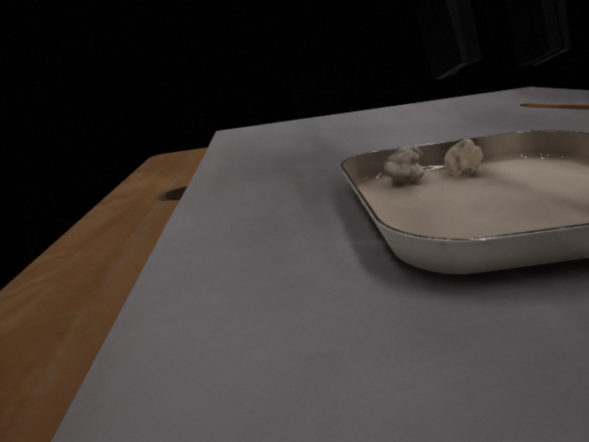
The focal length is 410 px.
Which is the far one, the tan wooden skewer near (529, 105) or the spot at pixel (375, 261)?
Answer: the tan wooden skewer near (529, 105)
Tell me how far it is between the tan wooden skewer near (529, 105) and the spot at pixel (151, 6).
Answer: around 131.7 centimetres
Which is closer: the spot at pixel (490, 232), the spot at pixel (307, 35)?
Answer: the spot at pixel (490, 232)
